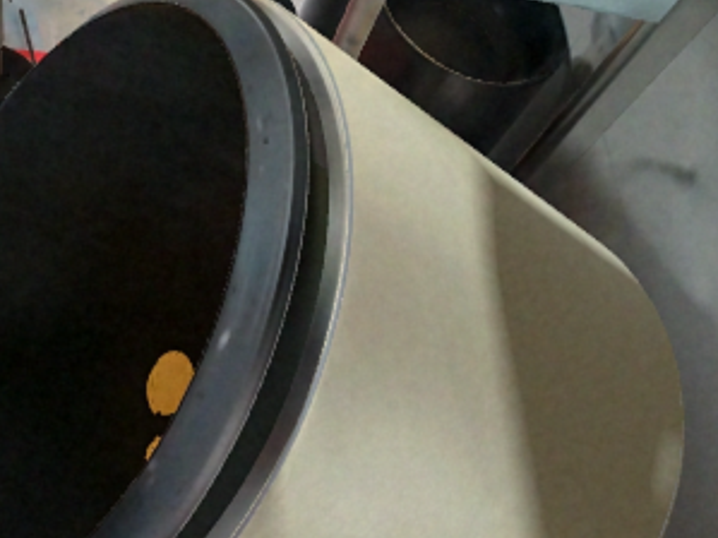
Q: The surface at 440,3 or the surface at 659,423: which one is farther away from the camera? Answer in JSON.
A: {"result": "surface at 440,3"}
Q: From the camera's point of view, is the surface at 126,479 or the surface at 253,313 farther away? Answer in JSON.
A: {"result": "surface at 126,479"}
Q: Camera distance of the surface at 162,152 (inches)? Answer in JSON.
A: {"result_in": 28.8}
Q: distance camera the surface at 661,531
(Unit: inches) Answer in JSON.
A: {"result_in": 26.9}
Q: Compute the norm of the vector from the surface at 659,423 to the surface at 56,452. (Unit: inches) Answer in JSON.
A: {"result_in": 18.1}
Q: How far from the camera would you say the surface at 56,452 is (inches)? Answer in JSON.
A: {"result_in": 28.0}
